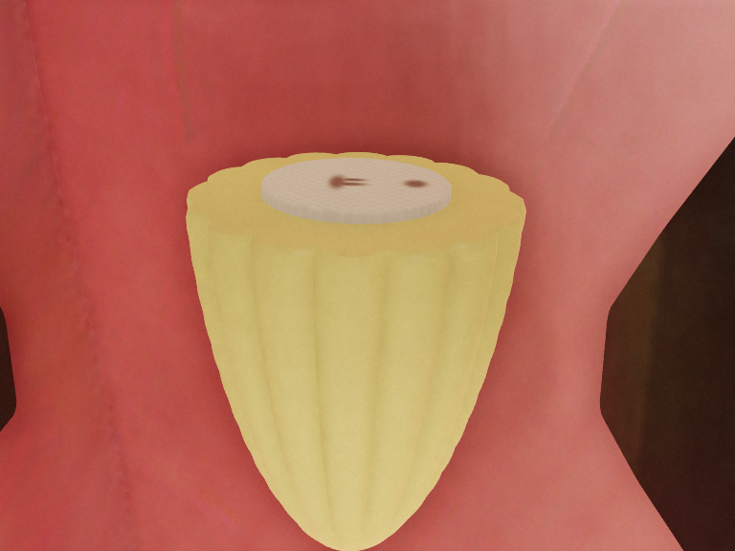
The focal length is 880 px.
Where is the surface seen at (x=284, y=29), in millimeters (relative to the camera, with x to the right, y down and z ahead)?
(-9, -28, 100)

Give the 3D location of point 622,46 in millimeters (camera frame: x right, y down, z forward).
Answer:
(29, -26, 100)

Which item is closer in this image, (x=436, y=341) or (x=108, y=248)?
(x=436, y=341)

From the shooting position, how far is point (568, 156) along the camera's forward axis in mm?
102

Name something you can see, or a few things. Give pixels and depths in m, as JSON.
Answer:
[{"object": "yellow toy", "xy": [297, 275], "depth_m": 0.073}]

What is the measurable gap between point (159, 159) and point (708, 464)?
0.224 ft

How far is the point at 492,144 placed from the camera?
0.102 metres

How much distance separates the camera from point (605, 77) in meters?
0.100

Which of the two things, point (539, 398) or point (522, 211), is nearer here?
point (522, 211)

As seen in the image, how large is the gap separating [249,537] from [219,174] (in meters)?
0.048

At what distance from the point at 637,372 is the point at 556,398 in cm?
2.7

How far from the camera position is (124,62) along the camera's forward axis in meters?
0.102

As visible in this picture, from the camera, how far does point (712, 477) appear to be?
0.065m

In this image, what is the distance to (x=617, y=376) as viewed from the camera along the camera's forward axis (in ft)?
0.286

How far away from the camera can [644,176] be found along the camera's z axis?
10.2cm

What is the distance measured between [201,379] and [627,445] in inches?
2.02

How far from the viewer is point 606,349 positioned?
0.091 meters
